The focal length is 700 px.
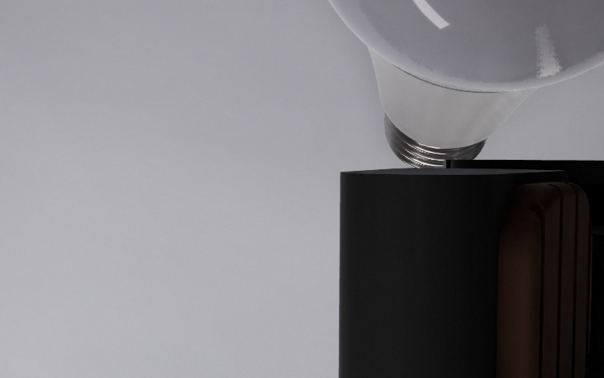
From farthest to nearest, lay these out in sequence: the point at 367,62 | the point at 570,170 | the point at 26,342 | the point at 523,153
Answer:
the point at 26,342, the point at 523,153, the point at 367,62, the point at 570,170

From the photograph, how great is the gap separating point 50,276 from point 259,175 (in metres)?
0.11

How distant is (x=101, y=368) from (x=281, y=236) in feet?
0.54

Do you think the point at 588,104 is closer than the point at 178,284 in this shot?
Yes

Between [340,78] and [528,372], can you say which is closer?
[528,372]

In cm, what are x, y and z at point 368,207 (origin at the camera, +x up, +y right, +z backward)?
(-0.1, 0.4, -4.6)

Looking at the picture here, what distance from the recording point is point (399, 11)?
0.09 metres

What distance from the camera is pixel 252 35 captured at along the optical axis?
0.17 meters

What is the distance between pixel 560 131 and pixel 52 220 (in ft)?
0.55

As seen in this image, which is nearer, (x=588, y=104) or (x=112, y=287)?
(x=588, y=104)

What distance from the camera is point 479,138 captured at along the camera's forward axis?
0.15 meters

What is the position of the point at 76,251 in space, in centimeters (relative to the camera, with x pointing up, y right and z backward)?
(-2.3, -8.3, -25.9)

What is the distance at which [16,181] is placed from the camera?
0.725 feet

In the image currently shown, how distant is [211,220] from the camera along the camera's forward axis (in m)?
0.24

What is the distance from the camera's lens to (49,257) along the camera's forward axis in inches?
10.34

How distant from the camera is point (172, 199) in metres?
0.23

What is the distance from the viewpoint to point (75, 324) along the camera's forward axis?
315mm

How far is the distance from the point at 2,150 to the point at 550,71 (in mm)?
166

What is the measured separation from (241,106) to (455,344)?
15.3 centimetres

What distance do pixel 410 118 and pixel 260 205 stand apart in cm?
9.8

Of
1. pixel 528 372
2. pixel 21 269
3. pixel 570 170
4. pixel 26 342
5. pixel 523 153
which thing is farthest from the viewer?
pixel 26 342

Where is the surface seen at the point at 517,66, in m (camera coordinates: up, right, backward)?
(0.016, 0.029, -0.094)

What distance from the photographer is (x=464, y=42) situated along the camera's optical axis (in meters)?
0.09
